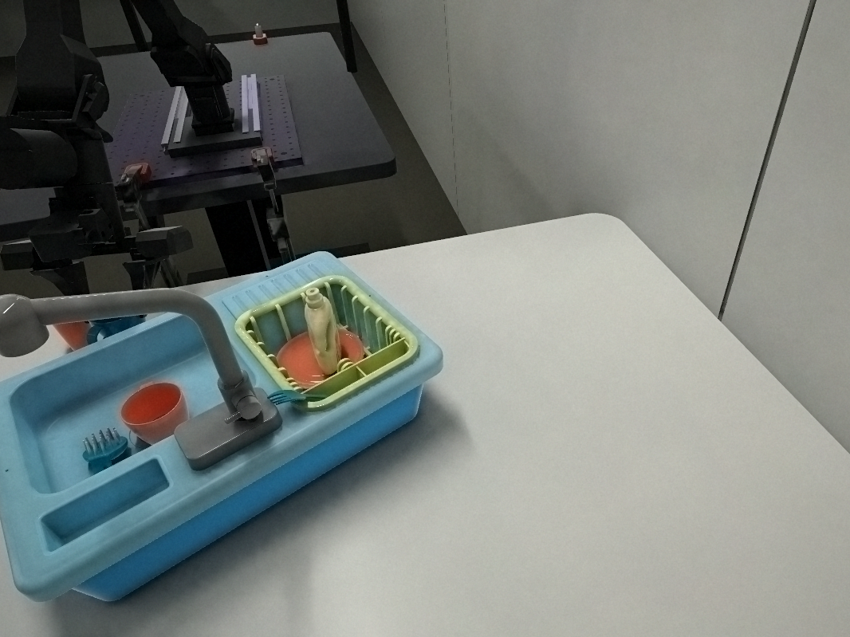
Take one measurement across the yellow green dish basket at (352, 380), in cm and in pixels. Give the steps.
Real span: about 14.0 cm
Opposite edges: (266, 372), (381, 306)
Span in pixels = sqrt((381 - 266)^2 + (372 - 306)^2) = 133 px
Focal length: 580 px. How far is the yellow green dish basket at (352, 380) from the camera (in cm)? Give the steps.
Depth = focal length * real span / span in pixels = 580 * 14.0 / 133 = 61.1 cm
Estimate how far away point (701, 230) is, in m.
0.78
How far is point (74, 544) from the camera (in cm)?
44.5
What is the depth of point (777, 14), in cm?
58.1
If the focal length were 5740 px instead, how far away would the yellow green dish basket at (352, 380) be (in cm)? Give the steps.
Depth = focal length * real span / span in pixels = 5740 * 14.0 / 133 = 604.2 cm
